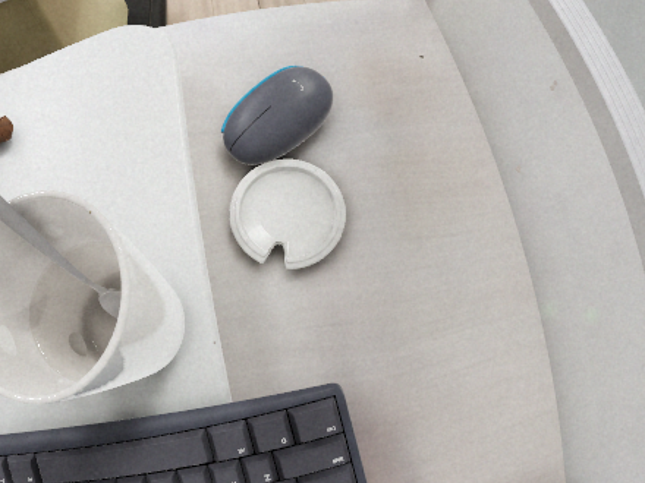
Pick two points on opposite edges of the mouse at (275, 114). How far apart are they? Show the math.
True size ≈ 6.2 cm
Edges: (253, 86), (300, 144)
Size in pixels = √((300 − 253)² + (144 − 86)²) = 75 px
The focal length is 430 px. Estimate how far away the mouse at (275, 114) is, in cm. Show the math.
Depth = focal length × true size ÷ size in pixels = 430 × 6.2 ÷ 75 = 35.5 cm
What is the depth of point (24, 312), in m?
0.19
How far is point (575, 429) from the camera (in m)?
0.28
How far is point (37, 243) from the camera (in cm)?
16.9
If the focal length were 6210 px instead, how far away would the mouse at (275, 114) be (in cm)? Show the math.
Depth = focal length × true size ÷ size in pixels = 6210 × 6.2 ÷ 75 = 513.4 cm
